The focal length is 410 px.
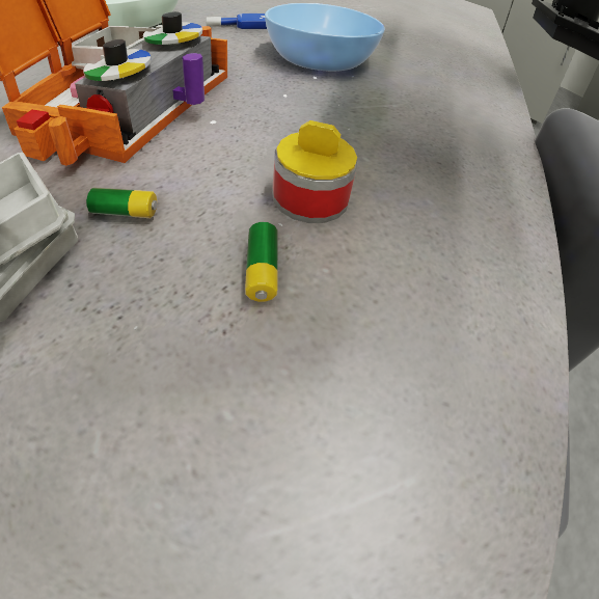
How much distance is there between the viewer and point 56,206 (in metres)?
0.197

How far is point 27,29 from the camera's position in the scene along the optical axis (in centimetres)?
25.4

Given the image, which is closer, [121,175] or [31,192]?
[31,192]

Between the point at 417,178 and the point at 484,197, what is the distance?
0.055 meters

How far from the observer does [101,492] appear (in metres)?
0.151

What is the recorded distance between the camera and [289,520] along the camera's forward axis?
154 millimetres

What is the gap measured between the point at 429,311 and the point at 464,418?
0.208 ft

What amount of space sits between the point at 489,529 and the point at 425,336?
105 millimetres

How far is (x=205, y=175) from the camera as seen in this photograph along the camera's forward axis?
27.1cm

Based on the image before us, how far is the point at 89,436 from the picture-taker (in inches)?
6.46

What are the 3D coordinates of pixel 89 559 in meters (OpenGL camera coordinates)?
(-0.087, -0.109, -0.133)

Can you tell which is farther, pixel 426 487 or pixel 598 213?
pixel 598 213

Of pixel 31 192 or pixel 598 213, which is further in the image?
pixel 598 213

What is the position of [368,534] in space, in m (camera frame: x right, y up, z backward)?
(0.030, -0.099, -0.153)

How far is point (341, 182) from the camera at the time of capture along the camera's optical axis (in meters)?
0.229

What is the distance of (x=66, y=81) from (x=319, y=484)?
1.332ft

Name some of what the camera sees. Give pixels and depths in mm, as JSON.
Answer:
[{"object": "food tin", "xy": [335, 192], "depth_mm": 234}, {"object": "yellow lid", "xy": [314, 142], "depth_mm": 228}, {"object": "orange box", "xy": [24, 5], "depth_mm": 241}, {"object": "blue bowl", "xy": [346, 31], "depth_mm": 418}, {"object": "battery", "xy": [259, 247], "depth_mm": 215}]

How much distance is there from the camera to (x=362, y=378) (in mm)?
196
